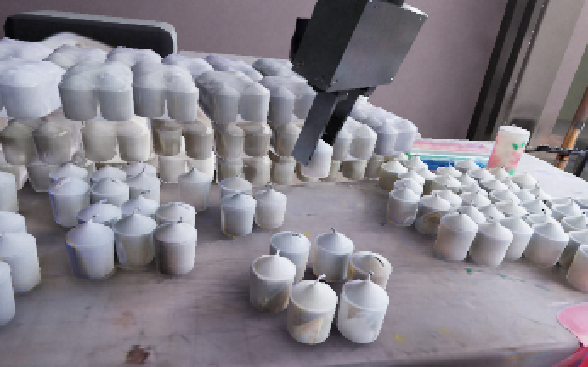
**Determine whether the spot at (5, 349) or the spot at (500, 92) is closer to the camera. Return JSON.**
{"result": "spot at (5, 349)"}

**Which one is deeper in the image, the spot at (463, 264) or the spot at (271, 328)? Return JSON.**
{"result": "spot at (463, 264)"}

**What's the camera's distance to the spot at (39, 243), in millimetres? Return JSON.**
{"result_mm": 394}

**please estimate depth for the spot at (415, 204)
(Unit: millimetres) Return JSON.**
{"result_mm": 505}

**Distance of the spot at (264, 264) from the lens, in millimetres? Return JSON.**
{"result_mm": 332}

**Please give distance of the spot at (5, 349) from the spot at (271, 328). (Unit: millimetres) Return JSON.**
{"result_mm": 189}

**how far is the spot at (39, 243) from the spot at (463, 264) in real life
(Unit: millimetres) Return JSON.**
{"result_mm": 442}

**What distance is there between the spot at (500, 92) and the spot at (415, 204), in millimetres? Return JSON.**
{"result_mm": 1755}

